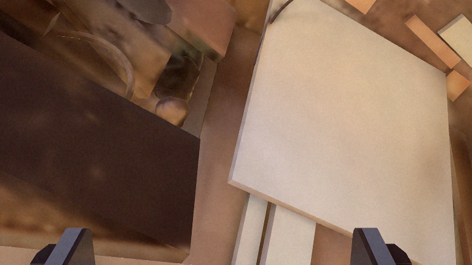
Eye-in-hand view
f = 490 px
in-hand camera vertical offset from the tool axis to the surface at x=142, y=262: Down by 1.5 cm
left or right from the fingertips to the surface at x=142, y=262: Left
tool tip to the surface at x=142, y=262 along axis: 0.9 cm
